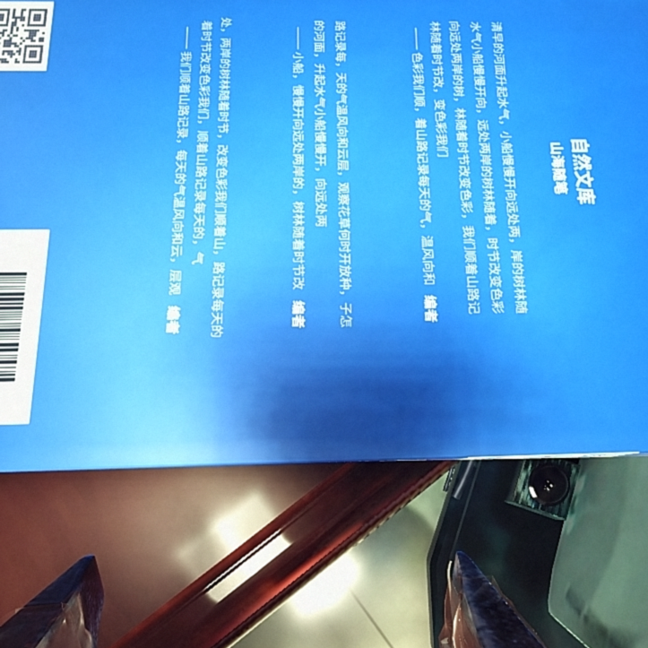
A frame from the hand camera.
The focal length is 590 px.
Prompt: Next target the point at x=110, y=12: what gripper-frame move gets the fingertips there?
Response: left by 5.3 centimeters; up by 9.2 centimeters; forward by 12.1 centimeters

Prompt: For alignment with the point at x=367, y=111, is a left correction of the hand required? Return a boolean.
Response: false

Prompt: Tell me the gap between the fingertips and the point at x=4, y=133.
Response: 13.9 centimeters

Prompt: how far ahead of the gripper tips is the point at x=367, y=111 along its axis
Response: 10.0 centimeters

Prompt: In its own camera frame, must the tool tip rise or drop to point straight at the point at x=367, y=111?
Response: up

